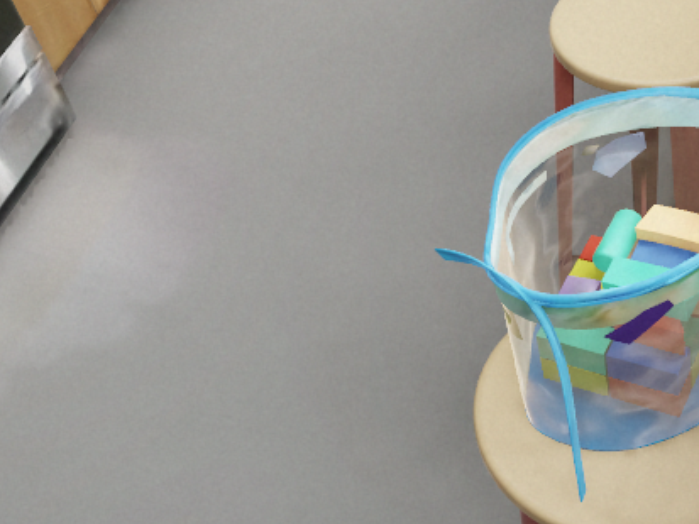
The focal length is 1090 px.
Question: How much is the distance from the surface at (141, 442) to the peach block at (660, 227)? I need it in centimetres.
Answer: 133

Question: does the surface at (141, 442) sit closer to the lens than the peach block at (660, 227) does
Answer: Nope.

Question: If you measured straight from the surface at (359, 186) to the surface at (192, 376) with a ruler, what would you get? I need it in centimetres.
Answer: 62

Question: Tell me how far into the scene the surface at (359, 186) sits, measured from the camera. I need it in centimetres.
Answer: 255

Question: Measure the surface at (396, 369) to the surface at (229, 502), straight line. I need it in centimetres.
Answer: 42

